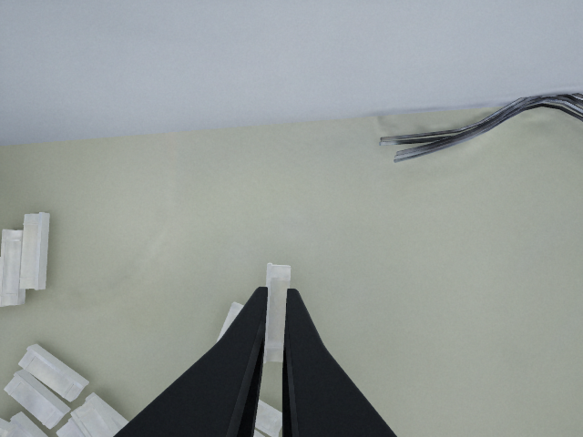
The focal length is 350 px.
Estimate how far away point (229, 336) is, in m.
0.076
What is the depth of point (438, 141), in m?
0.144
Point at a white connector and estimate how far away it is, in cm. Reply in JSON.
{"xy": [40, 222], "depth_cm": 14.1}
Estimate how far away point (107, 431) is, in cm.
12.8
